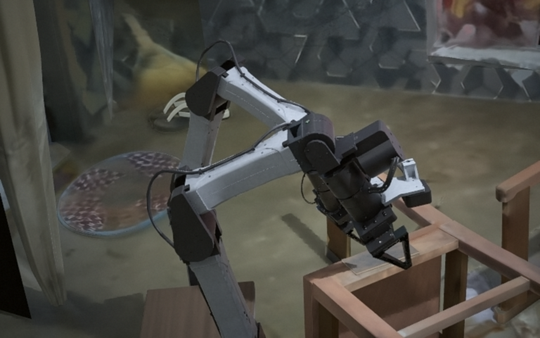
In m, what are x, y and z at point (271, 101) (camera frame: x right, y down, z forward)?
(0.002, -0.130, 2.128)

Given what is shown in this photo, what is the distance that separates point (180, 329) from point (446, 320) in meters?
0.564

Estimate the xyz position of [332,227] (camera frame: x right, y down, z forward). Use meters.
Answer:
(0.165, 0.152, 2.875)

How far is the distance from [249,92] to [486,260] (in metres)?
0.611

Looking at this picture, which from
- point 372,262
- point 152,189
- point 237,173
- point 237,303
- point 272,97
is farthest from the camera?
point 152,189

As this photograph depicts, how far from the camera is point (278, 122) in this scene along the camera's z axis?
211.9 cm

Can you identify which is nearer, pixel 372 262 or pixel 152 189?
pixel 372 262

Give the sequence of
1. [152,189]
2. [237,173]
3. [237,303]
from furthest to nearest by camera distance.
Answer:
[152,189], [237,303], [237,173]

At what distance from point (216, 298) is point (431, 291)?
78.2 cm

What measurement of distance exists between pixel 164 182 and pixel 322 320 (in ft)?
3.998

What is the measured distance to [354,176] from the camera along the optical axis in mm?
1687

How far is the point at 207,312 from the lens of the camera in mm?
2342

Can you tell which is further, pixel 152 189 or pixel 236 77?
pixel 152 189

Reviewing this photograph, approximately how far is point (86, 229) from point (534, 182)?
131.2 centimetres

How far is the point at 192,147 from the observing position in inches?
91.06

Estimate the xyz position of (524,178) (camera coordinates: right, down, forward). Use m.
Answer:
(0.583, 0.022, 2.518)

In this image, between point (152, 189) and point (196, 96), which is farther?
point (152, 189)

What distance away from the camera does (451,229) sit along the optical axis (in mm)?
2368

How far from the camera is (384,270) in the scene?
7.402 feet

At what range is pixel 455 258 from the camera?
238.5 centimetres

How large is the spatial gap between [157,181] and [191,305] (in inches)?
41.66

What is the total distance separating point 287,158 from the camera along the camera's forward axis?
1659 millimetres

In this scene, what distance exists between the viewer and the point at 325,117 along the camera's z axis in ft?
5.543
